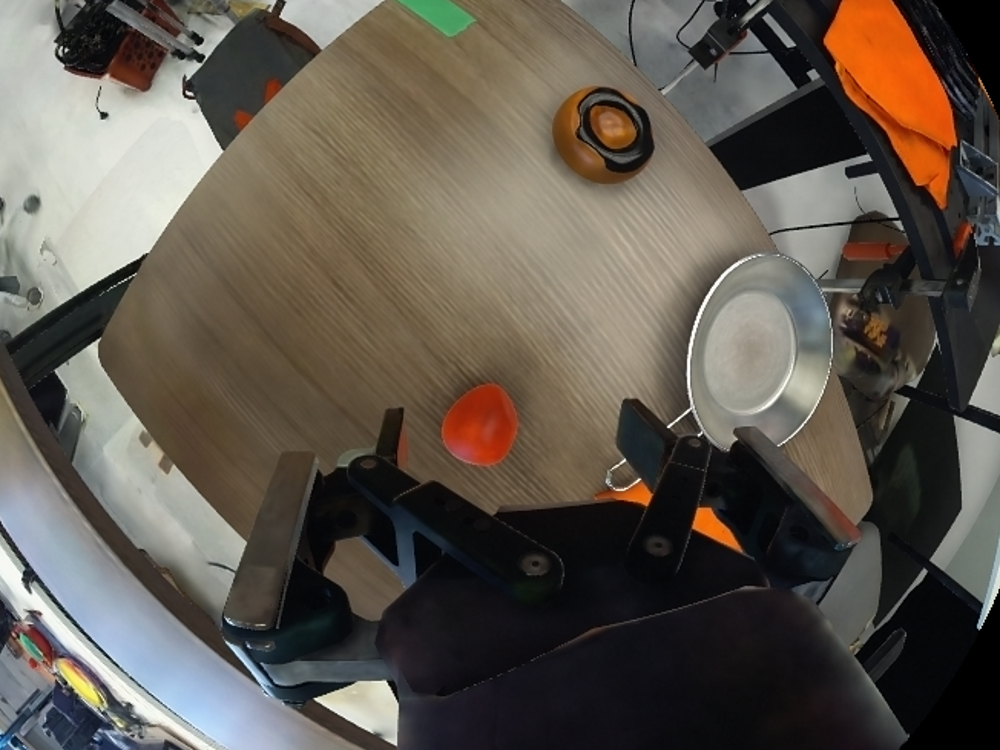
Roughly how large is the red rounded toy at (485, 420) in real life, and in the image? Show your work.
True size ≈ 4.5 cm
Edge pixels: (460, 458), (504, 392)
Size in pixels = sqrt((504 - 460)^2 + (458 - 392)^2) = 79 px
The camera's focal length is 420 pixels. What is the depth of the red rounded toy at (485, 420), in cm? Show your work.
Depth = focal length * true size / size in pixels = 420 * 4.5 / 79 = 23.9 cm
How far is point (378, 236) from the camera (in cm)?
24.0
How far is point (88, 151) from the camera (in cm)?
93.1
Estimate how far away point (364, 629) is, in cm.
6.7
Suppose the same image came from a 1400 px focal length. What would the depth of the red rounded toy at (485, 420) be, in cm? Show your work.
Depth = focal length * true size / size in pixels = 1400 * 4.5 / 79 = 79.7 cm
